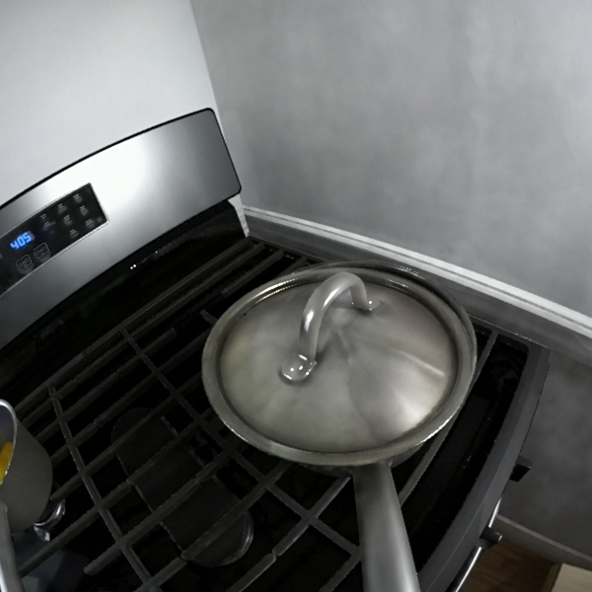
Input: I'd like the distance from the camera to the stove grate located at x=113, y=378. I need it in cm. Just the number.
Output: 38.0
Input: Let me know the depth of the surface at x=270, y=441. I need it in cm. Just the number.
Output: 16.9
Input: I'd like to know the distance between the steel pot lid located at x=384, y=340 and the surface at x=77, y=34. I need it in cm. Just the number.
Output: 66.2
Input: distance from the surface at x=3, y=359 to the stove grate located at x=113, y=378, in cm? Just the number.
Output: 20.9
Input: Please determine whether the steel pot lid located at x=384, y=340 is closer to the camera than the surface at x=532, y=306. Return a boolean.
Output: true
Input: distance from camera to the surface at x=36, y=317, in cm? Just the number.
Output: 36.8
